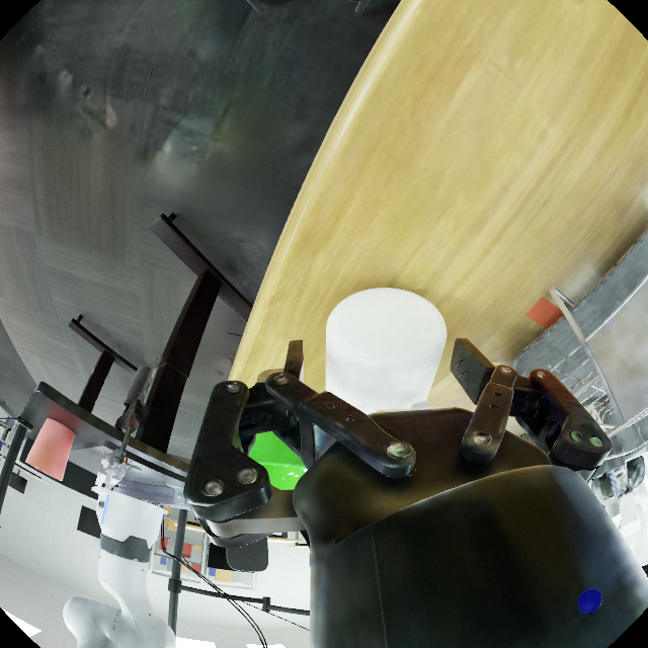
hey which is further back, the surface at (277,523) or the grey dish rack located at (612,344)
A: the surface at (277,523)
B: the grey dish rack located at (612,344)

B

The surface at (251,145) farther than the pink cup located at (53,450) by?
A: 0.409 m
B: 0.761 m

A

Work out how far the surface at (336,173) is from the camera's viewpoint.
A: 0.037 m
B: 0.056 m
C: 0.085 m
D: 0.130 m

D

